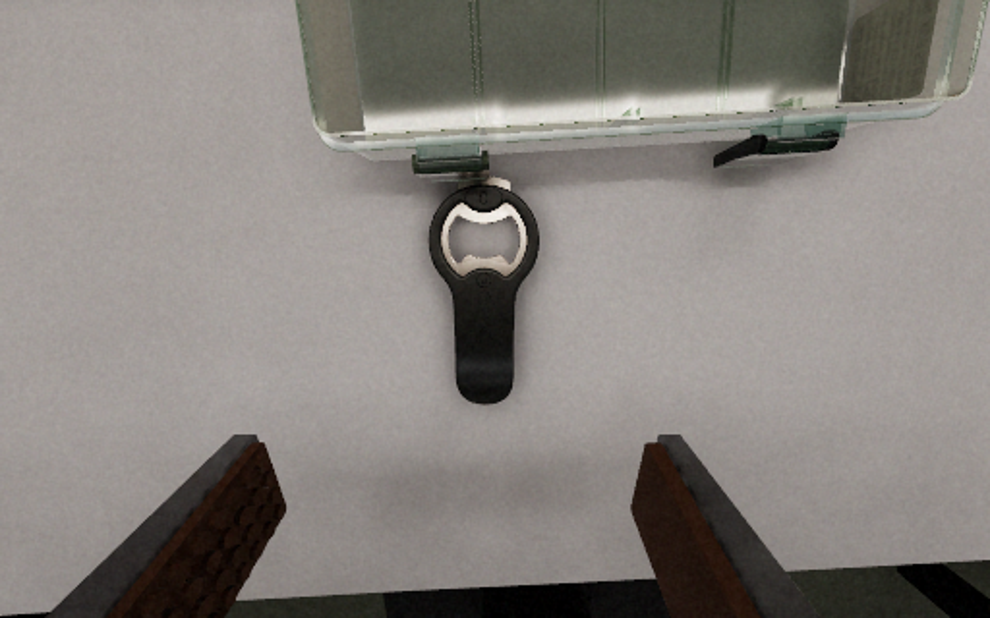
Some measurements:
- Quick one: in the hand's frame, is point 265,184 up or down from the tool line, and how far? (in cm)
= up 5.0
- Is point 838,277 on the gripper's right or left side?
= right
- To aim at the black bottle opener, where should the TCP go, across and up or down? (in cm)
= right 0.1, up 1.4
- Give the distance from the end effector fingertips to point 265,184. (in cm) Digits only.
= 13.6
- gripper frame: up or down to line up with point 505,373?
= down
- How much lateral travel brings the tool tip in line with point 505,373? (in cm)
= right 1.2
